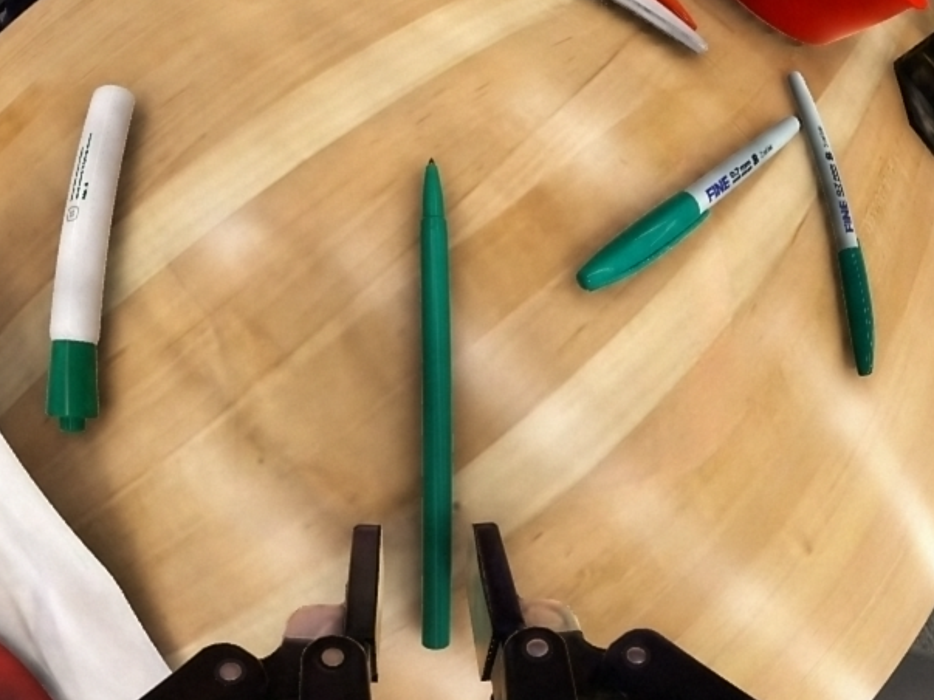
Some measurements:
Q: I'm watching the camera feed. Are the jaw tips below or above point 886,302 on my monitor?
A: below
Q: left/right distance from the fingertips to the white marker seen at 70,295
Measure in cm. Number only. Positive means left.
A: 10.8
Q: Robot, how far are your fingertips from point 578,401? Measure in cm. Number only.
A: 6.1
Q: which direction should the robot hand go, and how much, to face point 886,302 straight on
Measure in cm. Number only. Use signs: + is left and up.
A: (-21.7, 5.6)
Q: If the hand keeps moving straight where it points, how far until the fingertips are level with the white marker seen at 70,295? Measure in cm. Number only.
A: 2.5
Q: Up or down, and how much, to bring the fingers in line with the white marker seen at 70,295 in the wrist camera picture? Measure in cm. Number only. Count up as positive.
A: 6.3
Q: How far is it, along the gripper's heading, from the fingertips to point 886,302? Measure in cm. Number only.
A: 3.6
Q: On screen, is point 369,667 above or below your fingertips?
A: below
